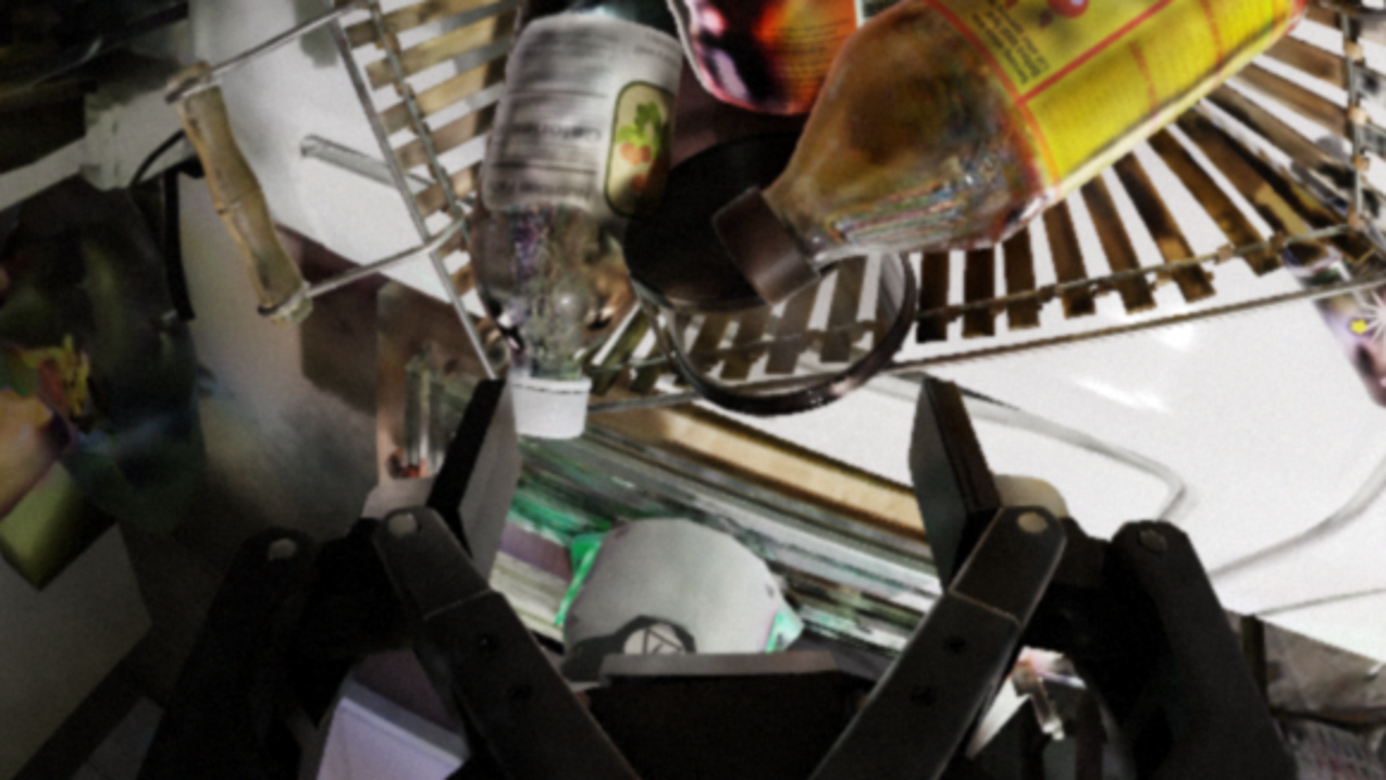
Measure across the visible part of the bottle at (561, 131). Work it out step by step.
Real size ≈ 6.3 cm
Edge pixels: (494, 116), (672, 158)
Size in pixels = sqrt((672 - 494)^2 + (158 - 116)^2) = 183 px
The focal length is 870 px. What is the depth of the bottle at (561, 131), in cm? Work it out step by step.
Depth = focal length * real size / size in pixels = 870 * 6.3 / 183 = 30.0 cm
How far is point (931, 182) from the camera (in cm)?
20.0
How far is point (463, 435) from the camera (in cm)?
14.3
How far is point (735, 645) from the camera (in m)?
0.534
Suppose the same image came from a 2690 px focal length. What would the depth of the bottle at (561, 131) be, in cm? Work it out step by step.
Depth = focal length * real size / size in pixels = 2690 * 6.3 / 183 = 92.6 cm
